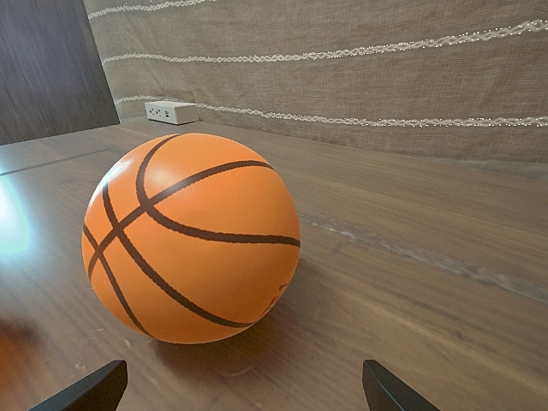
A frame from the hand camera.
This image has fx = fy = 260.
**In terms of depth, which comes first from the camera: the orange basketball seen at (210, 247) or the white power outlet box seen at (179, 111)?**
orange basketball

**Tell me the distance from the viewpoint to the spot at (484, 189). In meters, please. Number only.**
0.339

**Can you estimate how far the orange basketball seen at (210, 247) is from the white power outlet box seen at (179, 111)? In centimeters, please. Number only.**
66.4

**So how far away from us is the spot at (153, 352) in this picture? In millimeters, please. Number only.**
156

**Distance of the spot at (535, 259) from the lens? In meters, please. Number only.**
0.223

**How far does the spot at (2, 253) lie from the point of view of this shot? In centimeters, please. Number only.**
24.0

